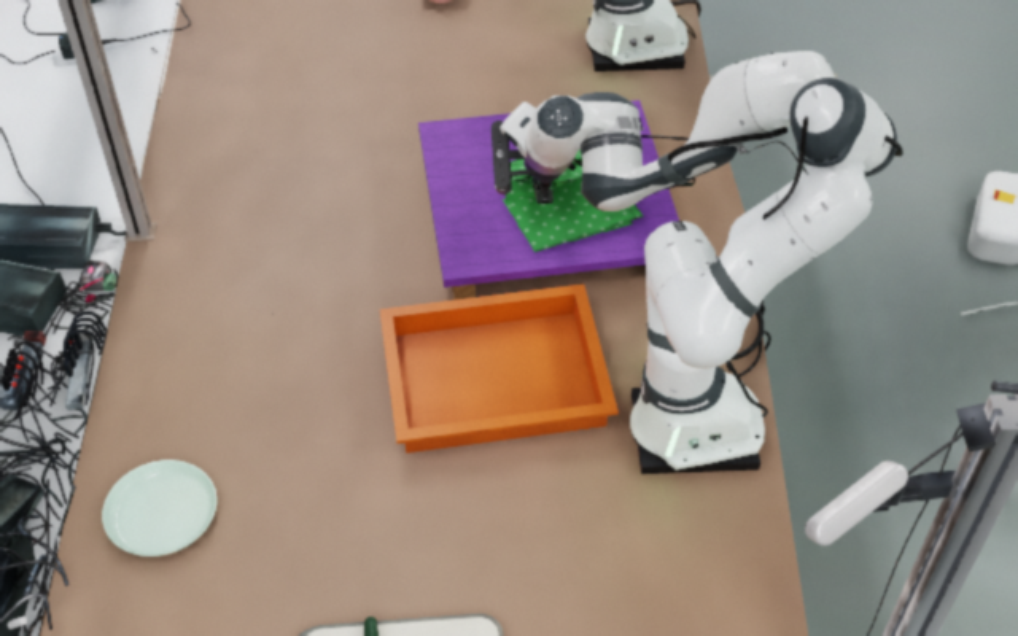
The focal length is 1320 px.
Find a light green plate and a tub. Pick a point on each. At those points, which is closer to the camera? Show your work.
Light green plate: at (145, 519), depth ≈ 215.8 cm
Tub: at (465, 349), depth ≈ 238.8 cm
Compare the depths: 215.8 < 238.8
Closer: light green plate
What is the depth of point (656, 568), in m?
2.10
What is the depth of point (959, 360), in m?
3.29
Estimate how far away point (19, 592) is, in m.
2.08
